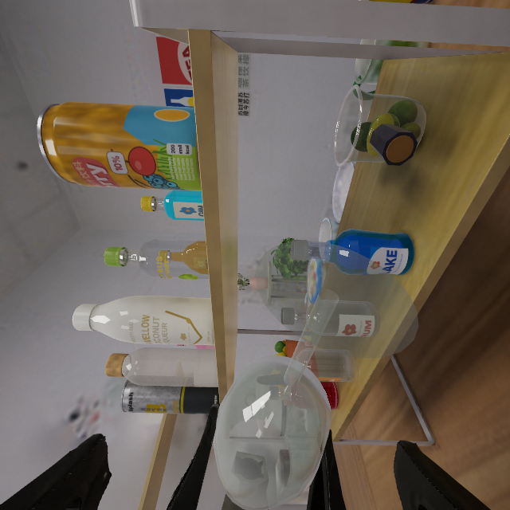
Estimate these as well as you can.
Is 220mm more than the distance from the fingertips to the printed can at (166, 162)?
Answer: yes
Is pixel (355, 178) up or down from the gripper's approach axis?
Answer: up
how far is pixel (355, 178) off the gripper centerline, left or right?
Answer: right 137mm
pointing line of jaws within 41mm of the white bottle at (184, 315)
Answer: no
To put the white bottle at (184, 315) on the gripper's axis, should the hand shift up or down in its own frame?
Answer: down
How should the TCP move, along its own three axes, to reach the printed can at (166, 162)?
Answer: left 58mm / up 97mm / forward 114mm
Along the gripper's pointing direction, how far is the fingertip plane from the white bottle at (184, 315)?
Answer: about 185mm
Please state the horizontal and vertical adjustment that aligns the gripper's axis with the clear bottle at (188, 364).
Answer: left 89mm / down 145mm
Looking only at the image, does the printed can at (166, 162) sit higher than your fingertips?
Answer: yes
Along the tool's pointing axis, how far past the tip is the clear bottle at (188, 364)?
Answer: about 223mm
